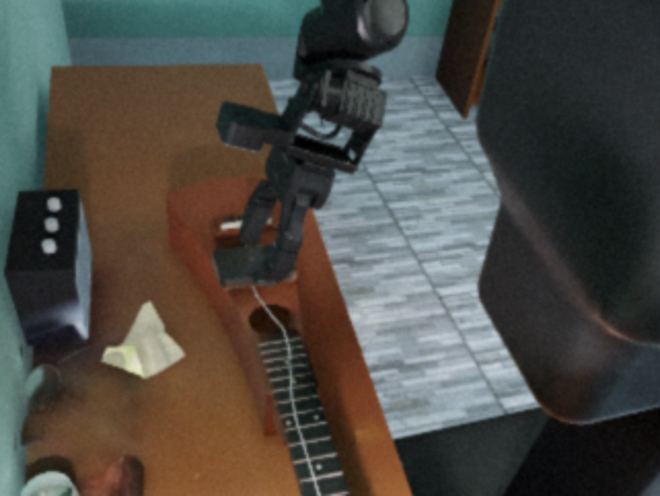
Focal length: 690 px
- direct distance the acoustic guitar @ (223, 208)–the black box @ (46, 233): 25.6 centimeters
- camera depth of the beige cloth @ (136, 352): 91.9 centimeters
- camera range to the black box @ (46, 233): 88.2 centimeters
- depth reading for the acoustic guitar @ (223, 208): 103.4 centimeters
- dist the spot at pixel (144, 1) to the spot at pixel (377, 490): 216.0 centimeters
